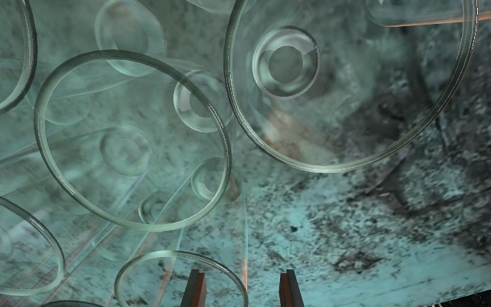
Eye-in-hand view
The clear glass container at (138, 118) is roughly 2.3 in across.
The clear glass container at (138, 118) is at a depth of 4.5 in.
